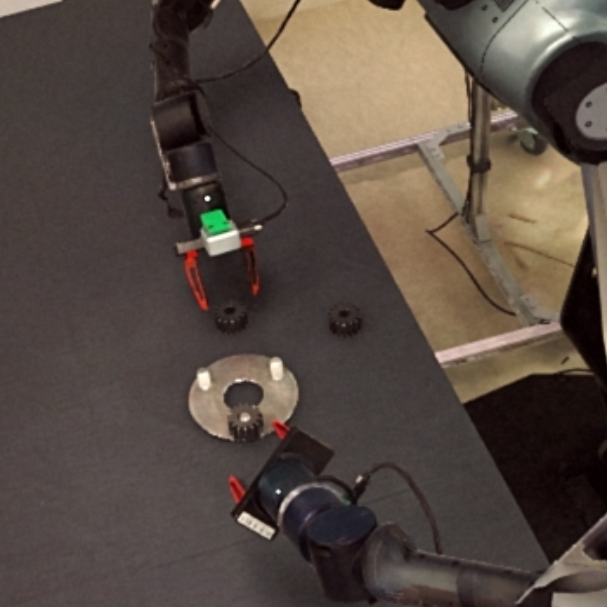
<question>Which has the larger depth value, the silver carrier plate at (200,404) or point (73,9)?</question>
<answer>Point (73,9).</answer>
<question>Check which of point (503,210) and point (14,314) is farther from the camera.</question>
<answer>Point (503,210).</answer>
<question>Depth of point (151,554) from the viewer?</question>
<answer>1.30 metres.</answer>
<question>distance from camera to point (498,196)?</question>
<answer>3.02 metres.</answer>
